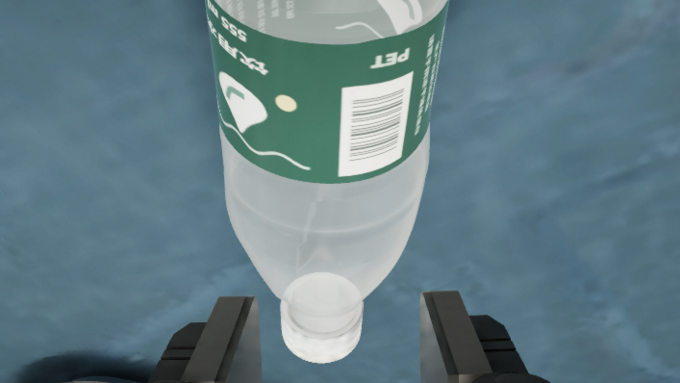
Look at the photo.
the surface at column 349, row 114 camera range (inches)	8
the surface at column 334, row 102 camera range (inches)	8
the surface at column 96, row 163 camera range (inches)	12
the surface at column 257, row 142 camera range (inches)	9
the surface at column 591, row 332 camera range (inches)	16
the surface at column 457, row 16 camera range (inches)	10
